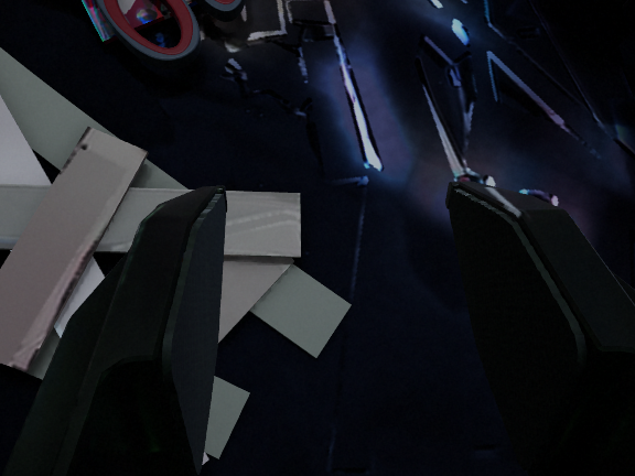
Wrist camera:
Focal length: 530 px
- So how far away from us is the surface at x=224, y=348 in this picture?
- 0.247m
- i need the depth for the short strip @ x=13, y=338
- 0.223m
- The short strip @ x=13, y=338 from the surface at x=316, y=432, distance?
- 0.141m
